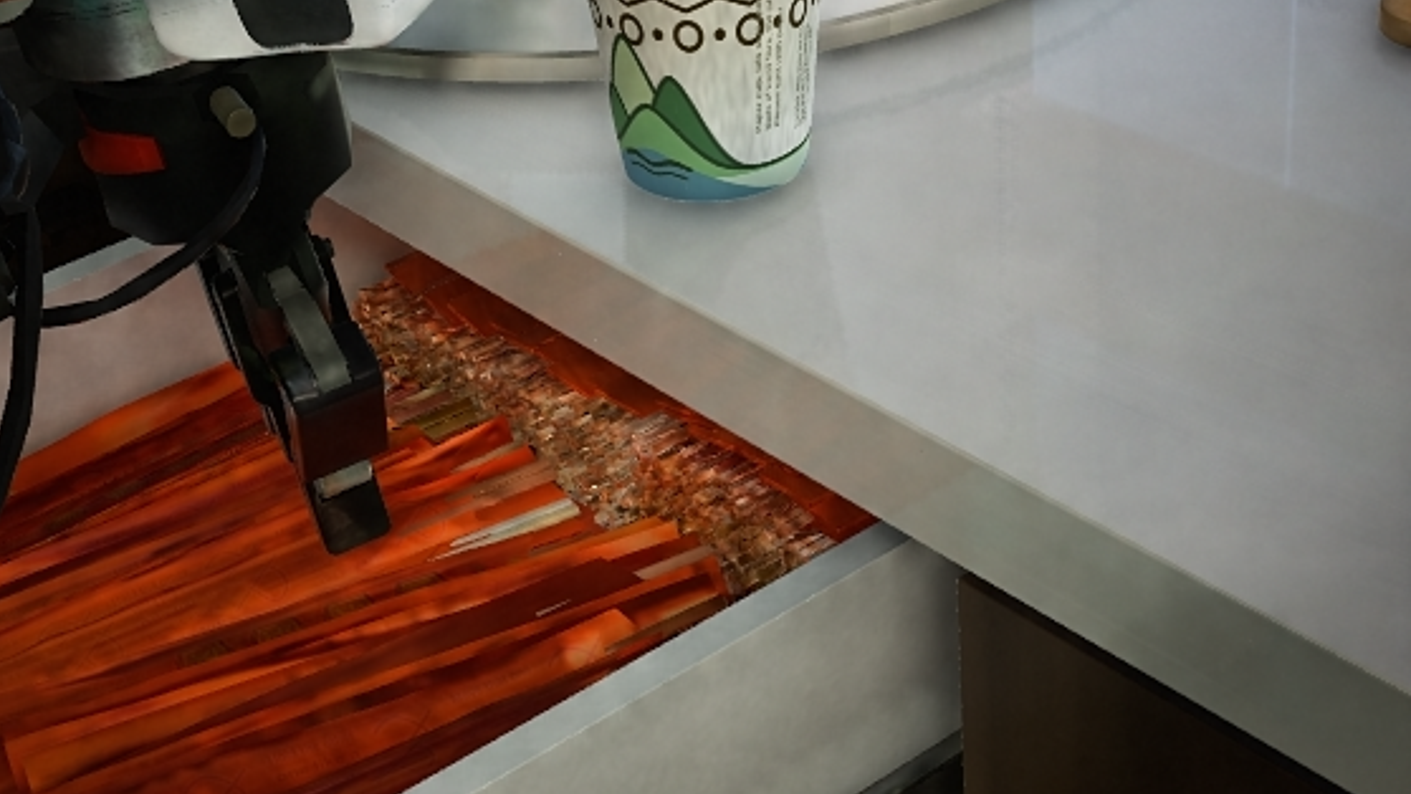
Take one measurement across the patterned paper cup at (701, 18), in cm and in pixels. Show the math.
True span ≈ 6.9 cm
Endpoints: (591, 18), (818, 18)
Span in the image = 818 − 591 = 227 px
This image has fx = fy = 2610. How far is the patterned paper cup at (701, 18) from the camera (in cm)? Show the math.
Depth = focal length × true span ÷ span in the image = 2610 × 6.9 ÷ 227 = 79.3 cm
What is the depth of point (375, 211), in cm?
89.5
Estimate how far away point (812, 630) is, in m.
0.744
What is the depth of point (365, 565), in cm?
88.9
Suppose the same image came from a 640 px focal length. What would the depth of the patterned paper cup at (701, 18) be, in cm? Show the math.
Depth = focal length × true span ÷ span in the image = 640 × 6.9 ÷ 227 = 19.5 cm
